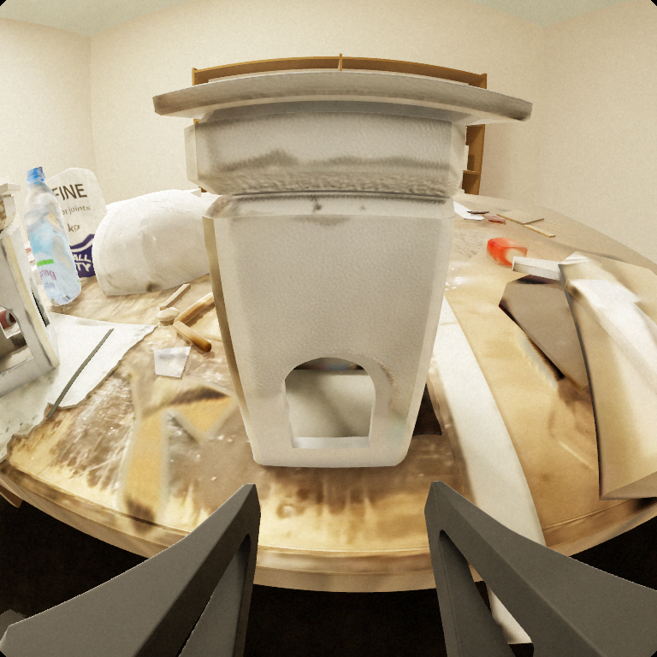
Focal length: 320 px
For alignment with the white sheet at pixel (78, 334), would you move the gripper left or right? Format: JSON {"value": "left"}
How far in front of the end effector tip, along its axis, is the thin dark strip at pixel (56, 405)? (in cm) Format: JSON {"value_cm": 11.5}
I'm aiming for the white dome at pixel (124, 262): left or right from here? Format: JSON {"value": "left"}
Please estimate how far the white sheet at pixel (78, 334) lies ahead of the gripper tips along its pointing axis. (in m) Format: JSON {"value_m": 0.235}
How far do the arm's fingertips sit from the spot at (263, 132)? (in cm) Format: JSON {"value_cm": 12.0}
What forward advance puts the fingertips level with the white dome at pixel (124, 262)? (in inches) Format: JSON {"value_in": 13.0}
